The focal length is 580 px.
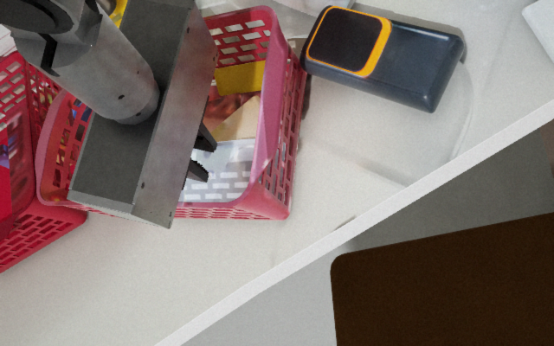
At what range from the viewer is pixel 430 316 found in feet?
2.367

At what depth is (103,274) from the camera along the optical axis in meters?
0.615

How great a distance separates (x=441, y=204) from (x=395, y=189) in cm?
79.8

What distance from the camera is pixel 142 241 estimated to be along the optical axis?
604mm

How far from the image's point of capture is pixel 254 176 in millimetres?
447

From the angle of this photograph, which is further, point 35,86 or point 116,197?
point 35,86

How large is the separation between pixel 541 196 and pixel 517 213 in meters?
0.056

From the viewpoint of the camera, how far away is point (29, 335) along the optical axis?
63.7 cm

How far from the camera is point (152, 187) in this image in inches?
14.67

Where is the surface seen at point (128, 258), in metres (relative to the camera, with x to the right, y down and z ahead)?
(-0.154, 0.089, 0.606)

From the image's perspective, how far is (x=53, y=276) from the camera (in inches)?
25.64

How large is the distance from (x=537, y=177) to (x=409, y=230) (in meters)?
0.276

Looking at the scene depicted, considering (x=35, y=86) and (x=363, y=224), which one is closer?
(x=363, y=224)

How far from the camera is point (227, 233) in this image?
0.555m

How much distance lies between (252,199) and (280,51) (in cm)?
12.6

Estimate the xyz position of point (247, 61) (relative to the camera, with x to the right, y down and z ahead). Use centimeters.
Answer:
(-3.0, -11.1, 58.3)

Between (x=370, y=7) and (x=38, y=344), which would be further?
(x=38, y=344)

